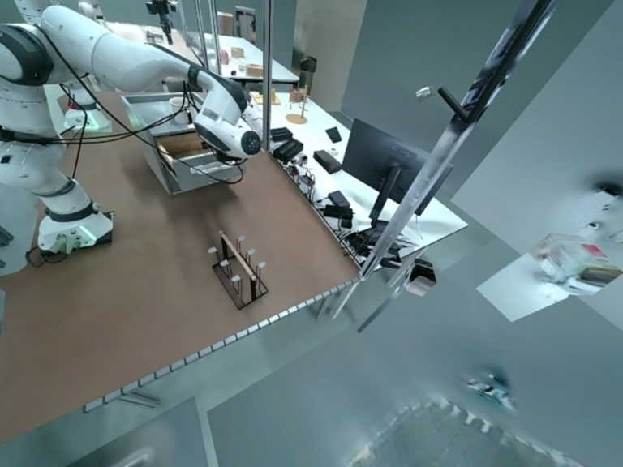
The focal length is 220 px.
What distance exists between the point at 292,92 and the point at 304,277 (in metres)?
2.230

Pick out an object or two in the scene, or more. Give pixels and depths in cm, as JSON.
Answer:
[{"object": "long dark box", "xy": [331, 164], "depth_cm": 159.2}, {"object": "cup holder", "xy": [252, 250], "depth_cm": 82.4}]

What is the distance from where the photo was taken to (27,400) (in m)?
0.578

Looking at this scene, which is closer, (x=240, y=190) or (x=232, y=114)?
(x=232, y=114)

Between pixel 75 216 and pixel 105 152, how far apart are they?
2.462ft

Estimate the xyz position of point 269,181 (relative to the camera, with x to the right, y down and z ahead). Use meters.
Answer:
(-0.265, -0.332, 1.394)

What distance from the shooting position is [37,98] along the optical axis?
572 mm

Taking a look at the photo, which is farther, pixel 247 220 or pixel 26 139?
pixel 247 220

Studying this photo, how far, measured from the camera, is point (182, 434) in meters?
1.101

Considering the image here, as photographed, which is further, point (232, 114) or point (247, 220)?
point (247, 220)

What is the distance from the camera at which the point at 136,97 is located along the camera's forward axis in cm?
107.3

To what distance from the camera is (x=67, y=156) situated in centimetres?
121.9

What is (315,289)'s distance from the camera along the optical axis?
3.089ft

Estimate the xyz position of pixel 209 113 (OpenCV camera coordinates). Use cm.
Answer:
(-27.2, -32.1, 58.6)

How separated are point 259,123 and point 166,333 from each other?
178.5cm

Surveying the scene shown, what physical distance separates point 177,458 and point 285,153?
5.860 feet

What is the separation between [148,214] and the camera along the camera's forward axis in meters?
1.052

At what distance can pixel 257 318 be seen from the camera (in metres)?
0.821
